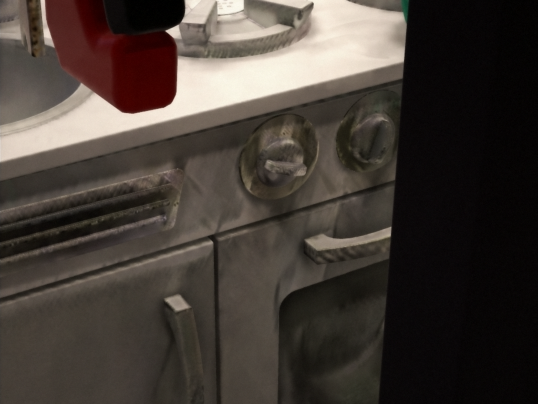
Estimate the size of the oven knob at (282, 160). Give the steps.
Physical size ≈ 3.4 cm
Endpoints: (256, 174), (302, 150)
Size in pixels = √((302 - 256)² + (174 - 150)²) = 52 px
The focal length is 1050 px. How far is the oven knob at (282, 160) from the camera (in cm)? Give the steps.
Depth = focal length × physical size / size in pixels = 1050 × 3.4 / 52 = 68.7 cm
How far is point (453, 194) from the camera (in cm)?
36.7
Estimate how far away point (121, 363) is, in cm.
66.9
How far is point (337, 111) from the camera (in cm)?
67.4
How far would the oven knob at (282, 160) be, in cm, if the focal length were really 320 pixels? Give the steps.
Depth = focal length × physical size / size in pixels = 320 × 3.4 / 52 = 20.9 cm
